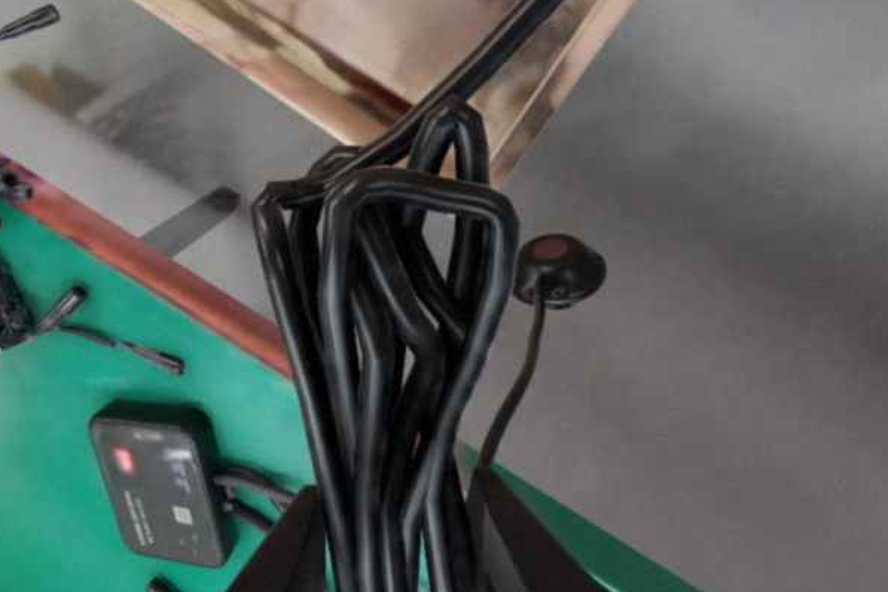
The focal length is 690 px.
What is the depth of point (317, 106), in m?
0.404
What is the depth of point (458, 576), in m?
0.104
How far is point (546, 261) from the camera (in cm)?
26.9
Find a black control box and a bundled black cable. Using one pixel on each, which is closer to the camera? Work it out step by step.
Black control box: at (146, 457), depth ≈ 39.5 cm
Bundled black cable: at (390, 490), depth ≈ 9.3 cm
Comparison: 9.3 < 39.5
Answer: bundled black cable
